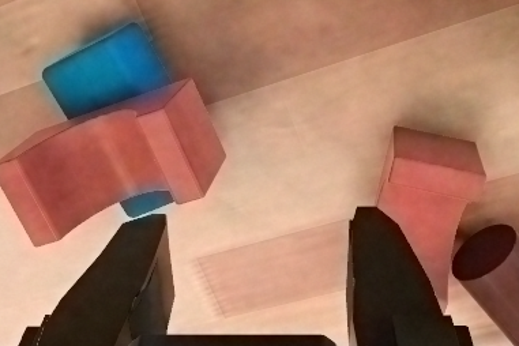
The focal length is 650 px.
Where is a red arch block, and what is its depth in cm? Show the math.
Location: (71, 181)
Opposite edges: (9, 202), (215, 131)
Size in the image = √((215 − 9)² + (202 − 131)²) = 218 px
Real size ≈ 6.6 cm
Depth = focal length × real size / size in the image = 650 × 6.6 / 218 = 19.7 cm
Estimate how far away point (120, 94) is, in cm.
21.5
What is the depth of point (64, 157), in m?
0.206
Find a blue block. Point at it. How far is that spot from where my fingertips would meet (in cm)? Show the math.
Where the fingertips would meet: pixel (257, 238), depth ≈ 16.1 cm
Blue block: pixel (89, 75), depth ≈ 21.4 cm
Ahead = object depth − fingertip depth = 21.4 − 16.1 = 5.3 cm
Right of the fingertips ≈ -5.8 cm
Down from the fingertips ≈ -4.2 cm
Distance = √(ahead² + right² + down²) = √(5.3² + (-5.8)² + (-4.2)²) = 8.9 cm
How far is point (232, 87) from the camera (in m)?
0.239
